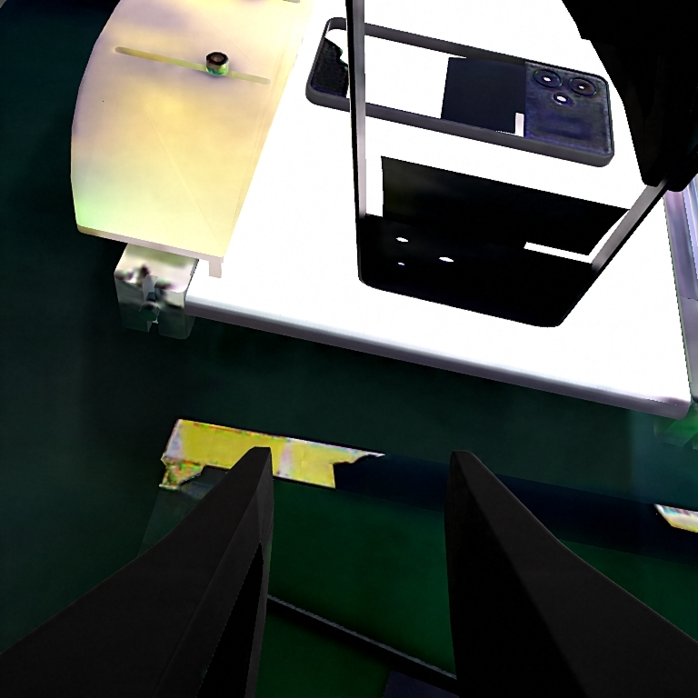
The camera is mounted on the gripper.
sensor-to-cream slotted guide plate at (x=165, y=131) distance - 34 cm
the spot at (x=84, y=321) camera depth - 42 cm
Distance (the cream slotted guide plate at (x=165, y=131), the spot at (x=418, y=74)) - 16 cm
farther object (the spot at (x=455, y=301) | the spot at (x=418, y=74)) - the spot at (x=418, y=74)
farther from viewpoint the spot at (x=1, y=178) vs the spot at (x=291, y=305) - the spot at (x=1, y=178)
